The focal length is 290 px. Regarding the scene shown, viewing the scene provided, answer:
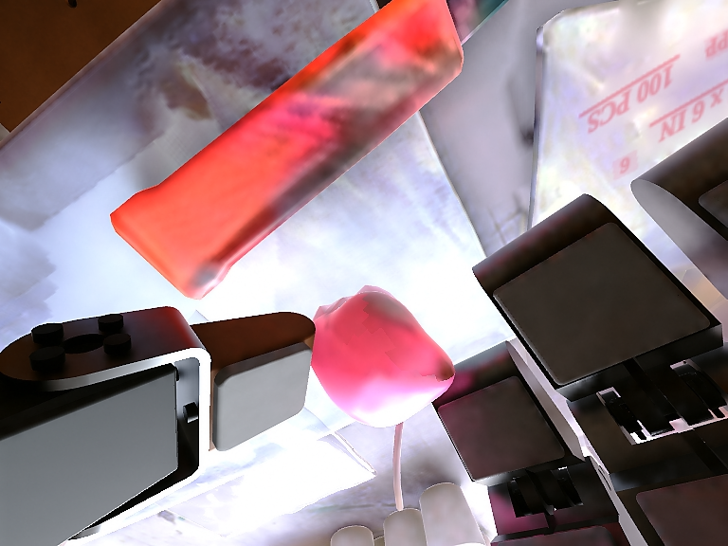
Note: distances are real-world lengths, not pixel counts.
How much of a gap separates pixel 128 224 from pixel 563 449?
137 mm

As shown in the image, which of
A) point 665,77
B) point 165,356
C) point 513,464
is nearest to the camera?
point 165,356

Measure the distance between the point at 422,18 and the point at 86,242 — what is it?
0.459 feet

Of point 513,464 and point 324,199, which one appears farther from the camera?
point 324,199

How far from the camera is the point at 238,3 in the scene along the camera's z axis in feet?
0.283

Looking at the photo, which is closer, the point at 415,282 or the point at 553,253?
the point at 553,253

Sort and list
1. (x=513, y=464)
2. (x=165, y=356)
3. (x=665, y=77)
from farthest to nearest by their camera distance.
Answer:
(x=665, y=77) > (x=513, y=464) > (x=165, y=356)

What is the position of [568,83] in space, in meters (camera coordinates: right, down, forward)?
(0.072, -0.066, 0.101)

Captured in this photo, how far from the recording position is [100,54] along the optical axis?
8.8cm

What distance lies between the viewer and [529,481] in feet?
0.272

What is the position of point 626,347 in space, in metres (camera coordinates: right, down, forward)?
(0.048, 0.014, 0.053)

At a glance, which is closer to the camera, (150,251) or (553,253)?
(553,253)

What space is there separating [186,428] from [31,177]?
105 millimetres

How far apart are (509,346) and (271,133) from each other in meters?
0.096

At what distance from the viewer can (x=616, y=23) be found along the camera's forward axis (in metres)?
0.093

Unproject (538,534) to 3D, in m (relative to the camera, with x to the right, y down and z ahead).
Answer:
(0.043, 0.065, 0.071)

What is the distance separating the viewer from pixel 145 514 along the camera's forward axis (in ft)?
0.600

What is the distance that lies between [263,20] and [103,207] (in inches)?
3.40

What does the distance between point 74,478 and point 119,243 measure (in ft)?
0.304

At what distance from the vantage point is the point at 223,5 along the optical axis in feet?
0.282

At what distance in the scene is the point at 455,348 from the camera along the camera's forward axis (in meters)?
0.148

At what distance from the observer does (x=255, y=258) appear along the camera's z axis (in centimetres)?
12.0

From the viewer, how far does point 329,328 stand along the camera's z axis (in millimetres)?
84
